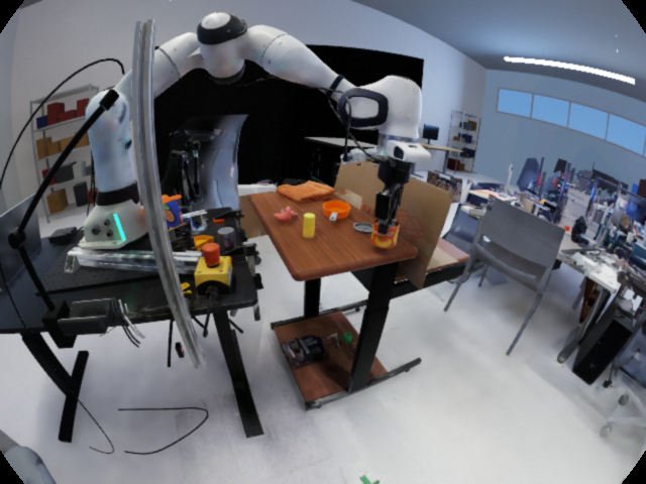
Q1. Tell me whether the yellow emergency stop box at (220, 275) is closer to the camera than the spot at pixel (423, 188).
A1. Yes.

Q2. Is the chair at (511, 250) more than 20 inches from where the picture was taken?
A2. Yes.

Q3. Is the orange folded towel at (302, 193) less than 80 inches away from where the picture was taken?
A3. Yes.

